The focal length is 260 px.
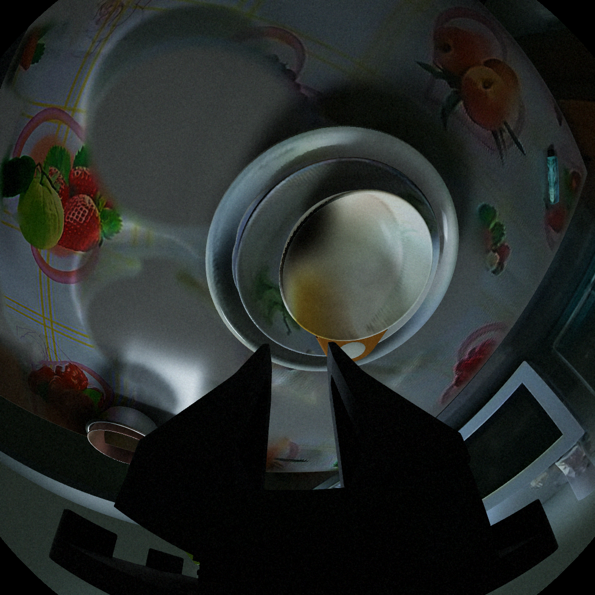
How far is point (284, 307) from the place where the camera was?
212mm

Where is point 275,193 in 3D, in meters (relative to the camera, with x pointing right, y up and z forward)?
(-0.014, 0.065, 0.155)

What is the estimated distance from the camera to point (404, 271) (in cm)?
19.4

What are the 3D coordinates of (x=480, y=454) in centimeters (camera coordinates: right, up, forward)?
(40.5, -34.6, 40.8)

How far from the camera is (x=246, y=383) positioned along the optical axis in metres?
0.075

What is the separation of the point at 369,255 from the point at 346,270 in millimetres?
23

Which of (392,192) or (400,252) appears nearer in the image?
(392,192)

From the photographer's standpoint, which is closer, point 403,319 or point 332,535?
point 332,535

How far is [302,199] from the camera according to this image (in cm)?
17.0

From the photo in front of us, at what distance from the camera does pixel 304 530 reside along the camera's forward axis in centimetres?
3.1

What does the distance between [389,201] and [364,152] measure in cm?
4.0

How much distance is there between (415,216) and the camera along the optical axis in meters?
0.151

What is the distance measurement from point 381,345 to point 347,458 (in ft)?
0.561

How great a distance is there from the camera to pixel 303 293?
0.654 ft

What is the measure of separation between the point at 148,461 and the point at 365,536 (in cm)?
4.2

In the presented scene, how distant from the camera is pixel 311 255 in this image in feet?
0.651

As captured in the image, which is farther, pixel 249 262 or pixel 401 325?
pixel 401 325
